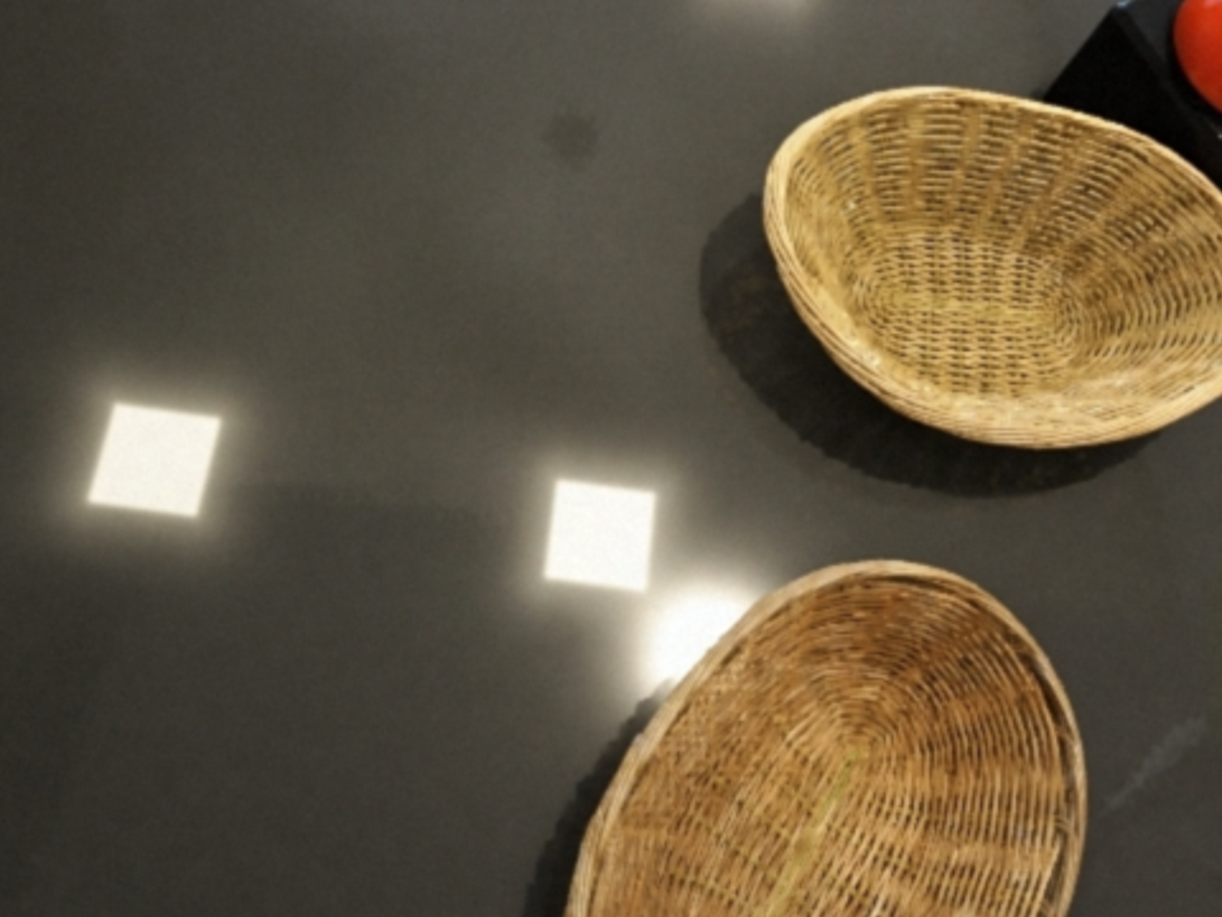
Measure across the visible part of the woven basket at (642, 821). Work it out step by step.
Actual size ≈ 18.0 cm
Edge pixels: (606, 789), (1086, 789)
Apparent size = 1086 - 606 = 480 px
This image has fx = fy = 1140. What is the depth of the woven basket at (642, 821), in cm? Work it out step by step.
Distance = focal length * actual size / apparent size = 1140 * 18.0 / 480 = 42.8 cm
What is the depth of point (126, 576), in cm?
45.3
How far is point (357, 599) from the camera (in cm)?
46.4
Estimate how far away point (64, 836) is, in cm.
41.8
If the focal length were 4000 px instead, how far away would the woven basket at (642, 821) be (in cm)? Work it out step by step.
Distance = focal length * actual size / apparent size = 4000 * 18.0 / 480 = 150.0 cm
